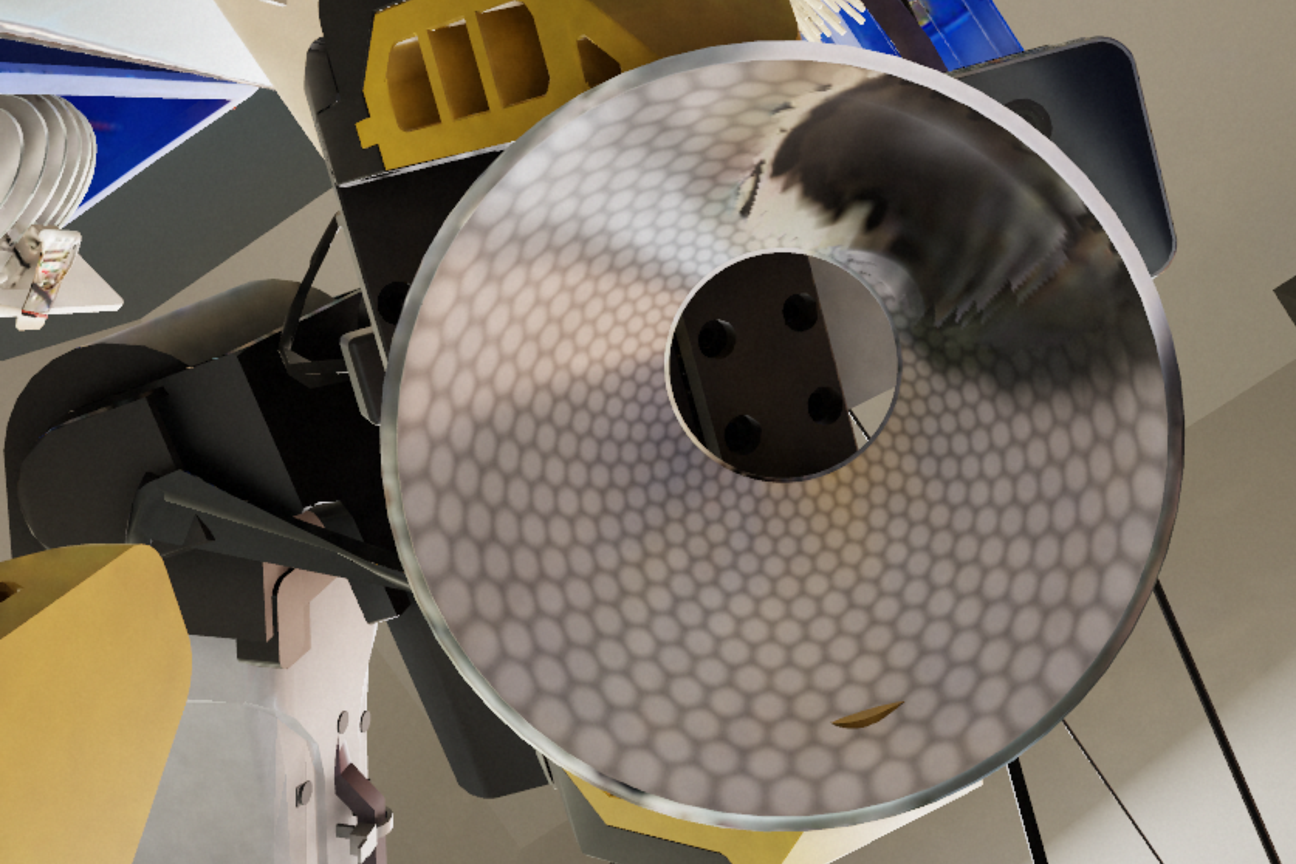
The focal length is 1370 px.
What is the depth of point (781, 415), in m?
0.221
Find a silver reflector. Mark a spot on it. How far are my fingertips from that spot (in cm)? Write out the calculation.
Where the fingertips would meet: pixel (814, 607), depth ≈ 9.8 cm
Silver reflector: pixel (734, 671), depth ≈ 14.9 cm
Ahead = object depth - fingertip depth = 14.9 - 9.8 = 5.1 cm
Right of the fingertips ≈ -0.8 cm
Down from the fingertips ≈ 2.0 cm
Total distance = √(ahead² + right² + down²) = √(5.1² + (-0.8)² + 2.0²) = 5.5 cm
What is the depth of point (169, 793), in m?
0.309
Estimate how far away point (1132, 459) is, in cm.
13.3
